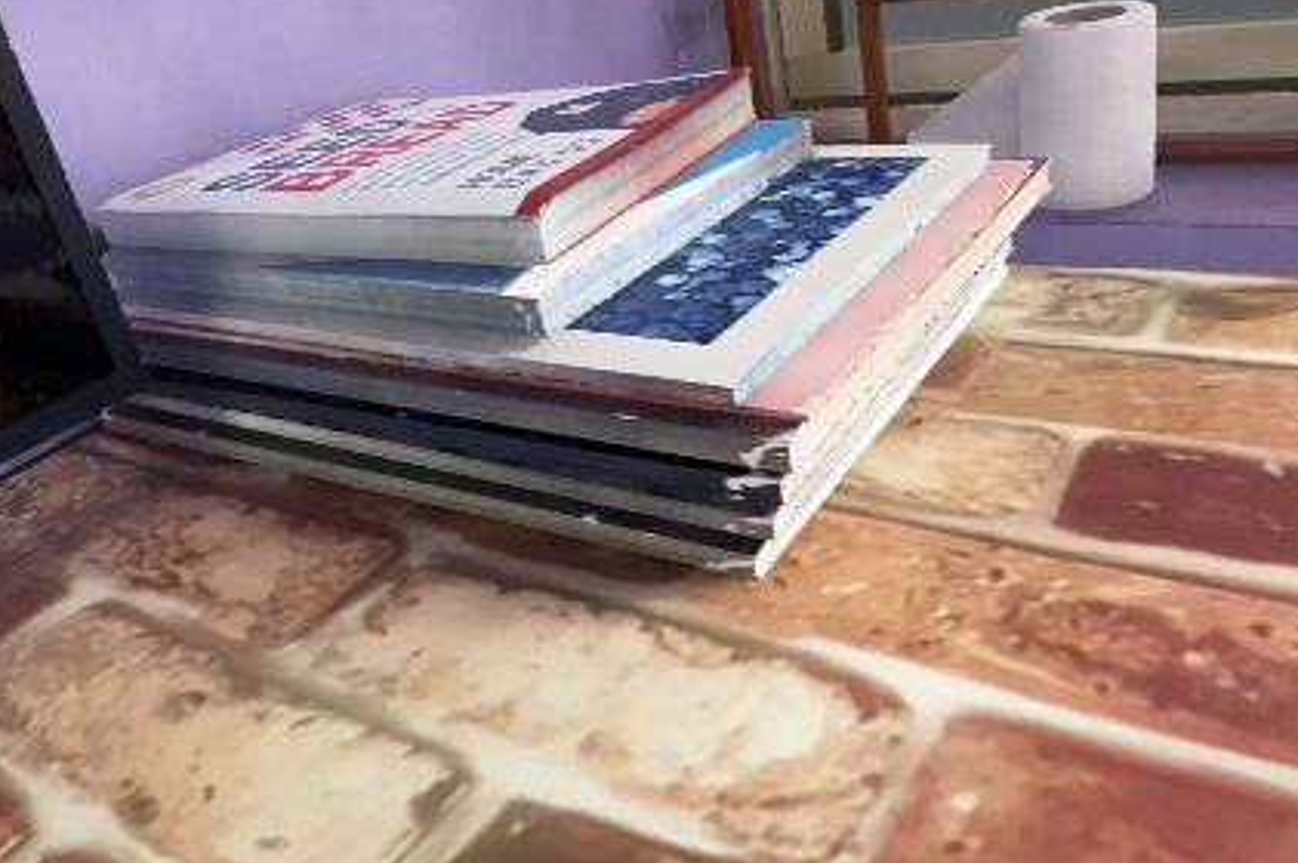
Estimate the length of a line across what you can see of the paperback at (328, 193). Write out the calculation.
Real span ≈ 23.9 cm
Edge pixels: (95, 214), (699, 161)
Apparent span = sqrt((699 - 95)^2 + (214 - 161)^2) = 606 px
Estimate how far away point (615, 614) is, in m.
0.279
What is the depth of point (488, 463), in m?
0.328
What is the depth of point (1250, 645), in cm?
23.1
